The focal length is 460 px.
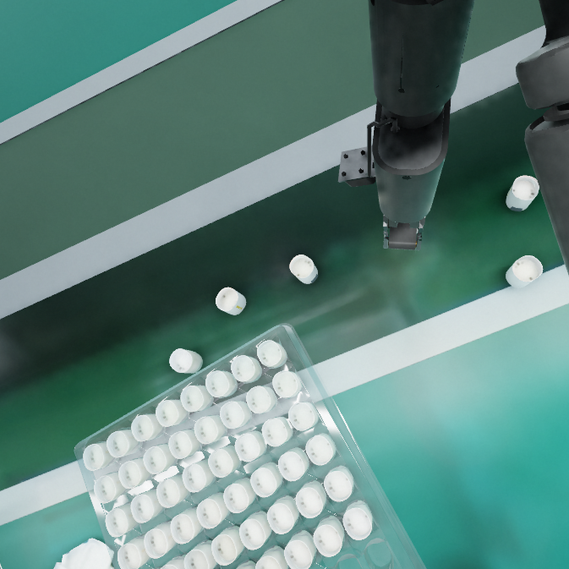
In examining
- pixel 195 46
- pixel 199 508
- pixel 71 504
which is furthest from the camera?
pixel 195 46

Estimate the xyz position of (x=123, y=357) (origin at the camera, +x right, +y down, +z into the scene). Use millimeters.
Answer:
(-219, 98, 628)

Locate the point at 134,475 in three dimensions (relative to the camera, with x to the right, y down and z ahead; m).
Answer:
(-0.180, 0.229, 0.559)

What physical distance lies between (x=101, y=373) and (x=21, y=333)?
0.487 ft

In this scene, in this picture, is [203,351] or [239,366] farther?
[203,351]

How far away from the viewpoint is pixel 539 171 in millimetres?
182

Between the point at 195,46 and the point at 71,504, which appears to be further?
the point at 195,46

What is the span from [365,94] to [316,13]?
0.535 ft

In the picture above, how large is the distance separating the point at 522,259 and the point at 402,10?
1.330 feet

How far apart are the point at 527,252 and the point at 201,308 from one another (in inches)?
16.10

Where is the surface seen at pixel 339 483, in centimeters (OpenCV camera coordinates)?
(6.0, 21.5, 50.5)

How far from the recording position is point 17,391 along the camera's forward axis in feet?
2.144

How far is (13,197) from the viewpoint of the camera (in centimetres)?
73.4

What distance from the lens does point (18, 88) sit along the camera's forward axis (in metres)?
0.781

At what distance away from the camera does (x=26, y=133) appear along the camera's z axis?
75.7 cm

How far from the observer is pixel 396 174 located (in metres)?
0.275

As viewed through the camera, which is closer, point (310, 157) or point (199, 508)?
point (199, 508)

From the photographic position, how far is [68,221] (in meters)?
0.700

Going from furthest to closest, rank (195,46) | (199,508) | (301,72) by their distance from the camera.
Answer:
(195,46) → (301,72) → (199,508)

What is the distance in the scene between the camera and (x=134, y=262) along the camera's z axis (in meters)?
0.656

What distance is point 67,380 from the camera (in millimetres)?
639

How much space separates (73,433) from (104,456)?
89 millimetres

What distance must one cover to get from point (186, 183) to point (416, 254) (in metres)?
0.339
